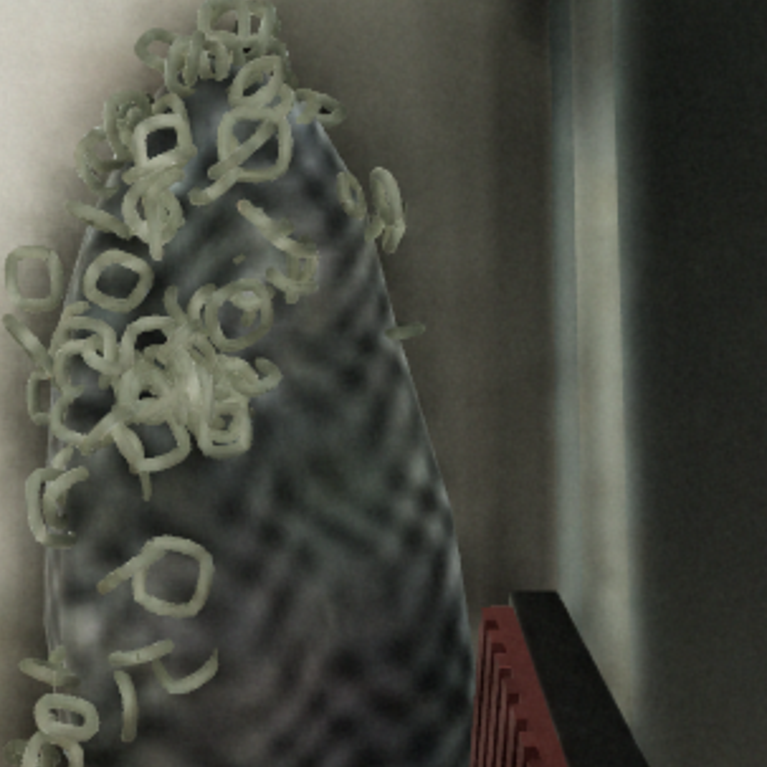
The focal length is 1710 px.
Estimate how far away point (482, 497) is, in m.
0.222
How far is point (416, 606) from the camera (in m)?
0.185
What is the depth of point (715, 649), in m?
0.203
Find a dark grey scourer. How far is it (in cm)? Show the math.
Location: (239, 522)
Endpoints: (28, 399), (417, 396)
Span in pixels = √((417 − 28)² + (399 − 396)²) = 389 px
Physical span ≈ 4.4 cm
Depth = focal length × physical span ÷ span in pixels = 1710 × 4.4 ÷ 389 = 19.3 cm
